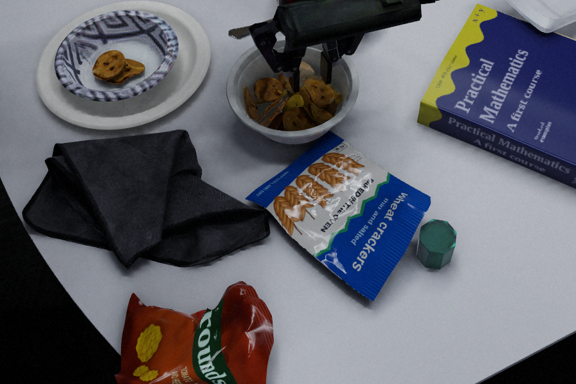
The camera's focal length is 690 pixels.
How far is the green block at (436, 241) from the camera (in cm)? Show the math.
Actual size ≈ 5.3 cm
Edges: (432, 268), (440, 220)
Size in the image = √((440 − 432)² + (268 − 220)²) = 49 px
Distance = focal length × actual size / size in the image = 690 × 5.3 / 49 = 74.6 cm
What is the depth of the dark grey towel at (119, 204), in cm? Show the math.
Actual size ≈ 22.7 cm
Edges: (22, 216), (225, 193)
Size in the image = √((225 − 22)² + (216 − 193)²) = 204 px
Distance = focal length × actual size / size in the image = 690 × 22.7 / 204 = 76.8 cm
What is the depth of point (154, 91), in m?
0.89
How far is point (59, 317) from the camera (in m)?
1.47
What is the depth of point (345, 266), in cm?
71.7
